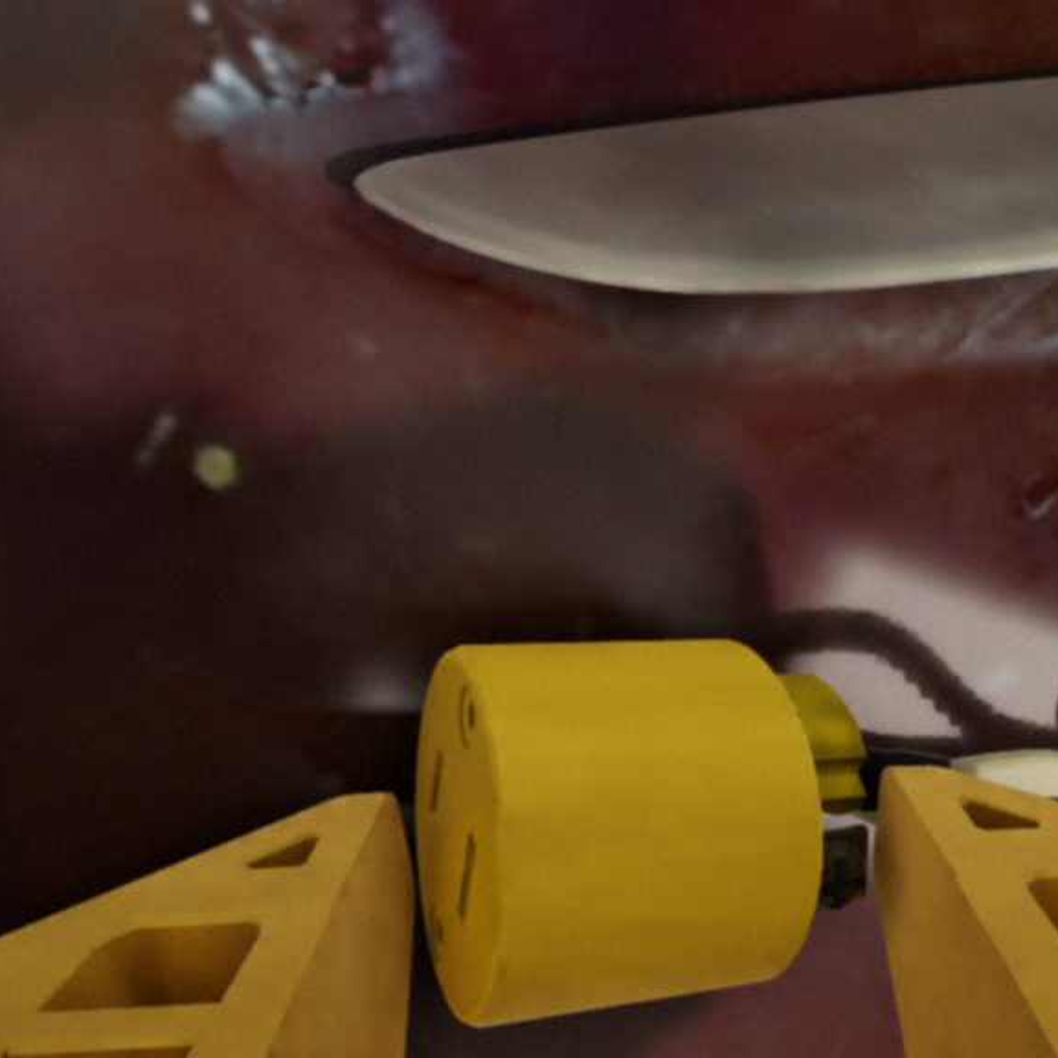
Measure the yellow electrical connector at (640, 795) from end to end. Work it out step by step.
True span ≈ 2.9 cm
Edge pixels: (637, 641), (645, 1000)
Span in pixels = √((645 - 637)² + (1000 - 641)²) = 359 px
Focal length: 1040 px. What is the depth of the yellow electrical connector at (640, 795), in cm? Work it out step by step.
Distance from the camera = focal length · true span / span in pixels = 1040 · 2.9 / 359 = 8.4 cm
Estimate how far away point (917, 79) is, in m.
0.120
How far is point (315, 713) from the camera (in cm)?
9.9
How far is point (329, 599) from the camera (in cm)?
9.9
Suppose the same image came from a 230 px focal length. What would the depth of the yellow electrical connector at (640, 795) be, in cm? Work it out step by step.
Distance from the camera = focal length · true span / span in pixels = 230 · 2.9 / 359 = 1.9 cm
